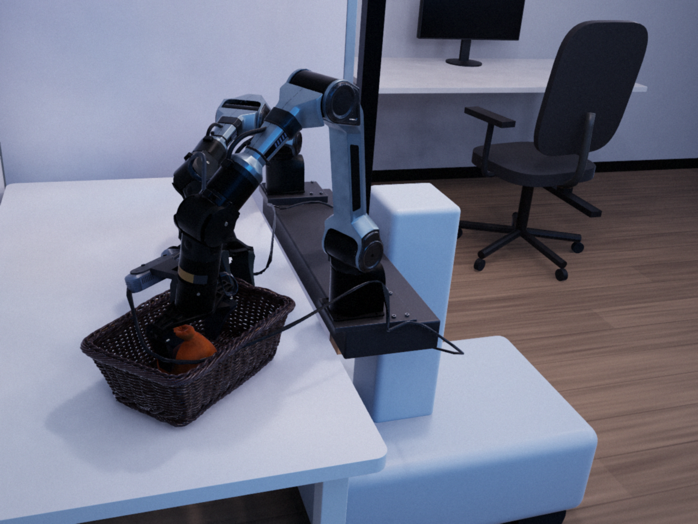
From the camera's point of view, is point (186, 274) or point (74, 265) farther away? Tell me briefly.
Depth comparison of point (74, 265) and point (186, 274): the farther is point (74, 265).
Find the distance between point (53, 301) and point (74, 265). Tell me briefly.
The direct distance between point (53, 301) and point (74, 265) works out to 0.15 metres.
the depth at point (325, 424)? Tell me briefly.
Point (325, 424) has a depth from the camera of 1.04 metres.
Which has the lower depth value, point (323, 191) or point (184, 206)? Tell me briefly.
Between point (323, 191) and point (184, 206), the lens is nearest to point (184, 206).
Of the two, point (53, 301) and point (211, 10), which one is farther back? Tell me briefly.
Between point (53, 301) and point (211, 10), the object deeper in the scene is point (211, 10).
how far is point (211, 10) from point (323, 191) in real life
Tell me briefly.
The distance separating point (323, 191) and point (211, 10) is roughly 0.55 metres.
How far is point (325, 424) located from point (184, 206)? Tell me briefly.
The 3D distance between point (325, 424) and point (184, 206) comes to 0.37 metres.
